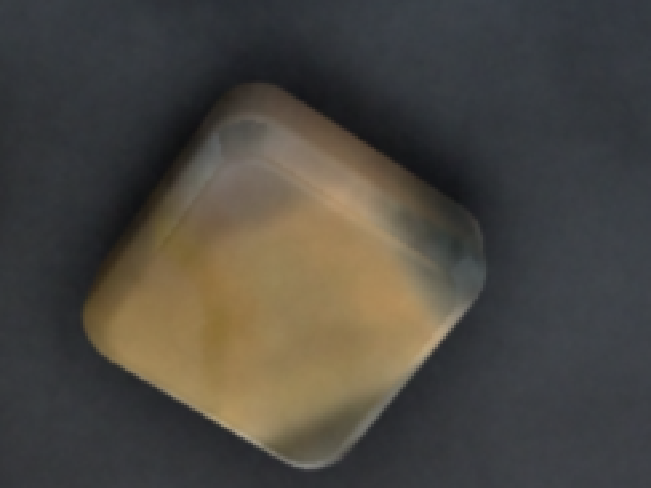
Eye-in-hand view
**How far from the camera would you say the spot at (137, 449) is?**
Approximately 17.4 cm.

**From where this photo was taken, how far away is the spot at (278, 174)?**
Approximately 14.2 cm.

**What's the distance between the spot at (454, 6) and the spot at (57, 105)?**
Approximately 4.4 cm.

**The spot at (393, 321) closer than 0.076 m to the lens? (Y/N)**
N.

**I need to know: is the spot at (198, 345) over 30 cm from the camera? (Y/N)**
N.

